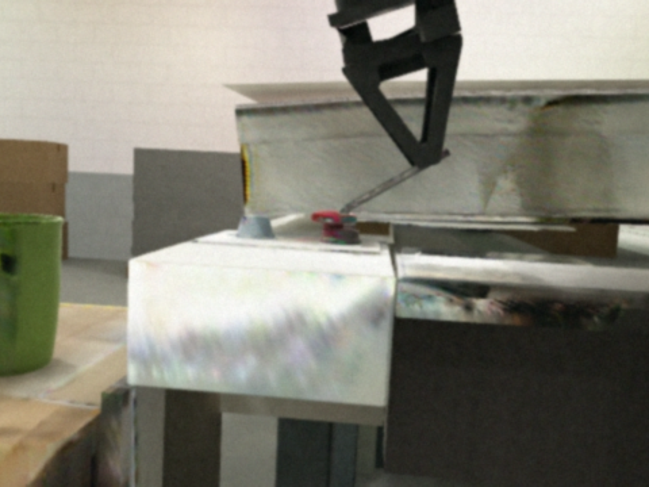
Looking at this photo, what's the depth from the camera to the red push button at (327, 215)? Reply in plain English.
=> Its depth is about 43.6 centimeters.
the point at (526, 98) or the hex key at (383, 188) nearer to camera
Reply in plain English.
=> The hex key at (383, 188) is nearer the lens.
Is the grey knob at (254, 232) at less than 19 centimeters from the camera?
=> No.
